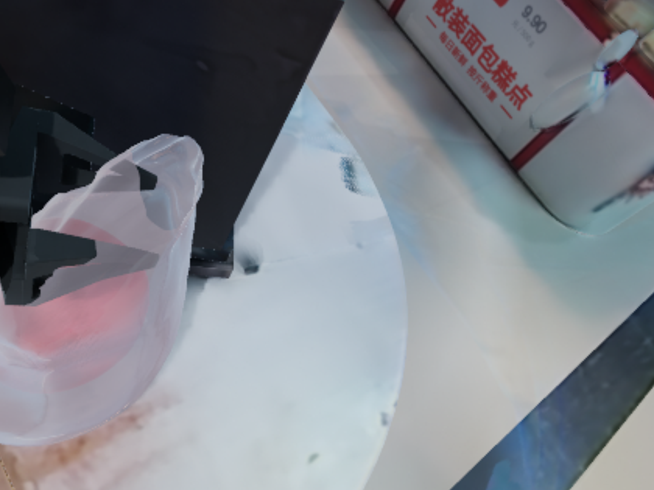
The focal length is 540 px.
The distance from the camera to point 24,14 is 1.2 ft.
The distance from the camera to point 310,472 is 2.0 ft.
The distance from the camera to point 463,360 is 5.9 ft.
